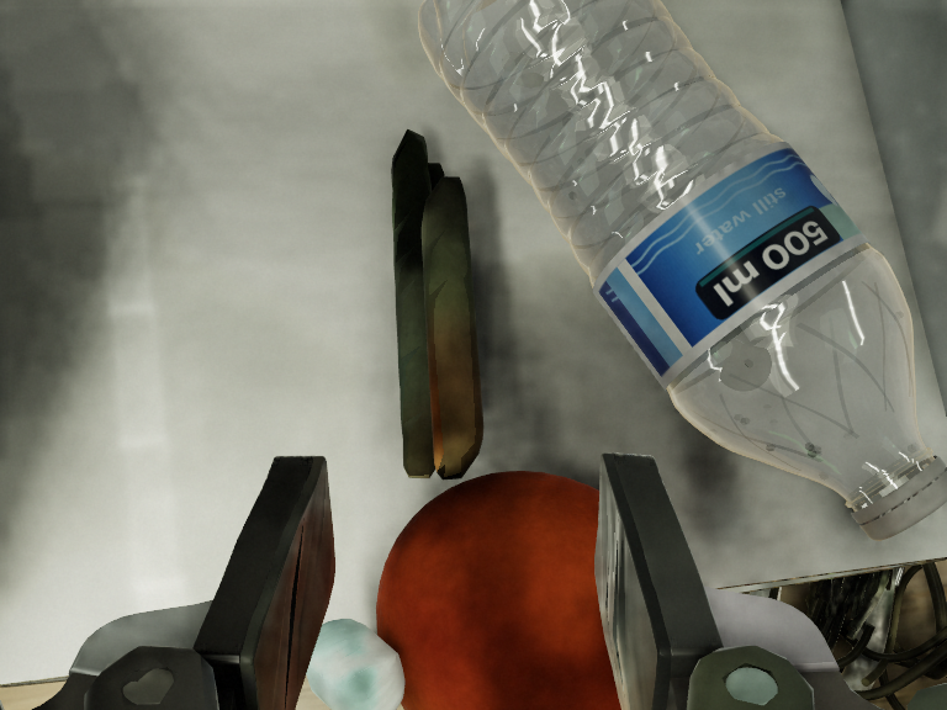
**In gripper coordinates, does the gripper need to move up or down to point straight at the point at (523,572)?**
Down.

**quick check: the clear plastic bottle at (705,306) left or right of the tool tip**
Right.

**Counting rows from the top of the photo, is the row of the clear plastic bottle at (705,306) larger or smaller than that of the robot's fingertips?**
Smaller.

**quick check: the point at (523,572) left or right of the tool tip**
Right.

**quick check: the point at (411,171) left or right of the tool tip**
Left.

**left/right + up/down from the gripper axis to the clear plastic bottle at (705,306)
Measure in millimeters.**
Right: 58 millimeters and down: 25 millimeters.

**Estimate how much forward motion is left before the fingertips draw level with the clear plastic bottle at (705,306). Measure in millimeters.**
113 millimeters.

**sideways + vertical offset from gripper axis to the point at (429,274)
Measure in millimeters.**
Left: 10 millimeters and down: 20 millimeters.

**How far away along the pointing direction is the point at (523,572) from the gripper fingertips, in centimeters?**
6.0 centimeters.

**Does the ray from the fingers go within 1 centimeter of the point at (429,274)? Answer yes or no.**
No.

